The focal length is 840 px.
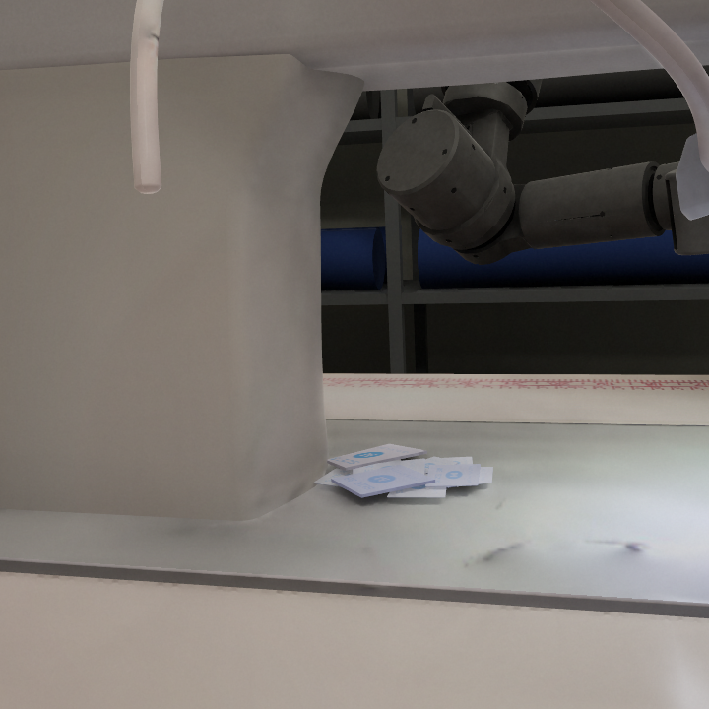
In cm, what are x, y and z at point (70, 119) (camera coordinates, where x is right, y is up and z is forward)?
(-9.6, 8.0, 28.6)

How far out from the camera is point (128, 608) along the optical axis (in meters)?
0.225

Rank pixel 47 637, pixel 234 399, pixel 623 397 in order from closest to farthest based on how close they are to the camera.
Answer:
pixel 47 637
pixel 234 399
pixel 623 397

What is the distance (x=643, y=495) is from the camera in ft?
0.950

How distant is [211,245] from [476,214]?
1.072ft

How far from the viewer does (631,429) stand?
1.220 feet

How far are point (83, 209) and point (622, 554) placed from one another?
206 millimetres

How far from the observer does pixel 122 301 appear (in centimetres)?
28.6

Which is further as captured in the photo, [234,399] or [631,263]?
[631,263]

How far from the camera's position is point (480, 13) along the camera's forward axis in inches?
9.76

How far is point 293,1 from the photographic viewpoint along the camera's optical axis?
260 millimetres

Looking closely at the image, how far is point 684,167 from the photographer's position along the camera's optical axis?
0.275 metres

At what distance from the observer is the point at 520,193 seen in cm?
60.6

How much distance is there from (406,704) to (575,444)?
19.8 cm

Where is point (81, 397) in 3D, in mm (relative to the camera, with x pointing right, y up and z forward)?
(-94, -15, 291)

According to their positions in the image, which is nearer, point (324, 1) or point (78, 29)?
point (324, 1)

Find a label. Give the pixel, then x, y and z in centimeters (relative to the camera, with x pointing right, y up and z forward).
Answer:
[353,482], at (-0.1, -4.5, 30.1)

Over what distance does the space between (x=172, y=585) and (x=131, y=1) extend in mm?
184
